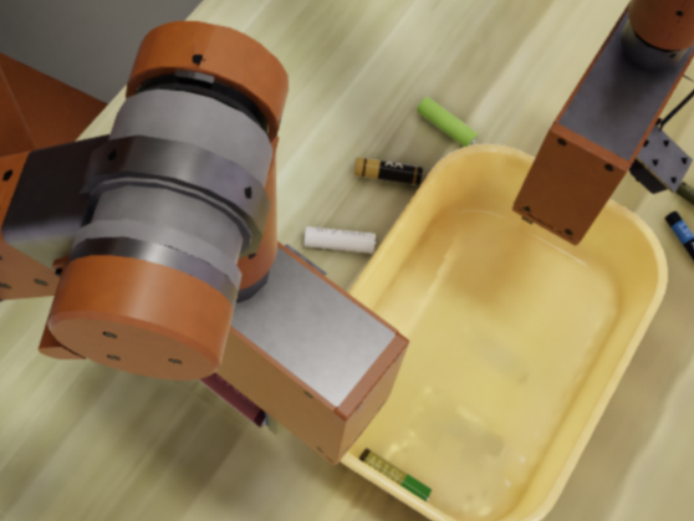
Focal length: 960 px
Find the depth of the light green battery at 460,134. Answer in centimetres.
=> 71.8 cm from the camera.
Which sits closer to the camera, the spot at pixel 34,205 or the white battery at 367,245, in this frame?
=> The spot at pixel 34,205 is the nearer one.
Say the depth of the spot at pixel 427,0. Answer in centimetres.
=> 78.3 cm from the camera.
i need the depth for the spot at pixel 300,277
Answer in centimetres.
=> Looks like 40.2 cm.
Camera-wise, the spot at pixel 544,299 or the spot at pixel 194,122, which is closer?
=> That's the spot at pixel 194,122.
